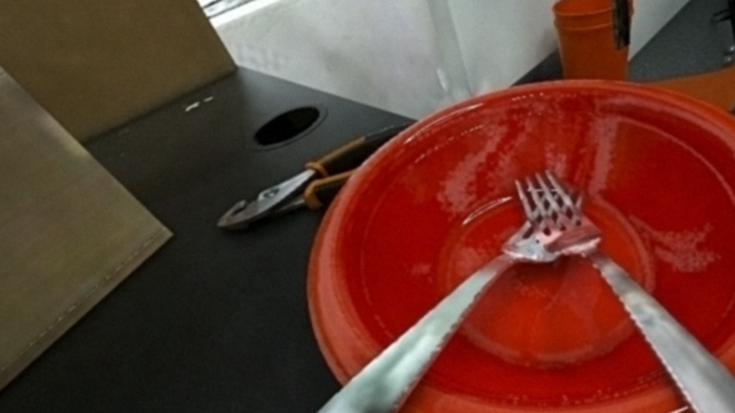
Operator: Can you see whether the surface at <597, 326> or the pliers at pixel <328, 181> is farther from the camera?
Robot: pliers at pixel <328, 181>
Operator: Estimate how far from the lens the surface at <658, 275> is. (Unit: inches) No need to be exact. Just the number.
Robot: 5
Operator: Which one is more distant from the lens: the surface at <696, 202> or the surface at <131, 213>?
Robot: surface at <131, 213>
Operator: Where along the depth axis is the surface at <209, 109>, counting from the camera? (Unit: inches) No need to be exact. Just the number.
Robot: 21
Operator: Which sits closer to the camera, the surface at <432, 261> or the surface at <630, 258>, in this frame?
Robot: surface at <630, 258>
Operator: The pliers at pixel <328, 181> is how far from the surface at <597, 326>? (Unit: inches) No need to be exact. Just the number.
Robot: 7
